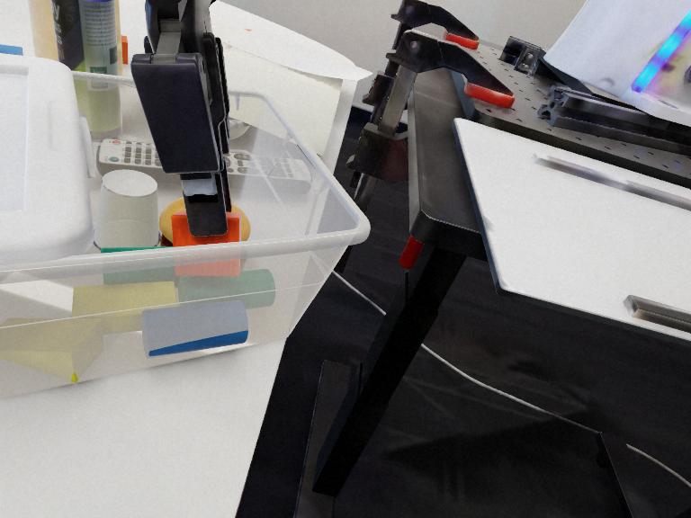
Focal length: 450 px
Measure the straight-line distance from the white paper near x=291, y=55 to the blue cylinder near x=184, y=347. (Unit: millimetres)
It comes to 595 mm.
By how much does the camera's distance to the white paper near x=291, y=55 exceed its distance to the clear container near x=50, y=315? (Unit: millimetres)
The gap is 525 mm.
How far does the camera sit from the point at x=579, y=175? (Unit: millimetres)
It's 310 mm away.
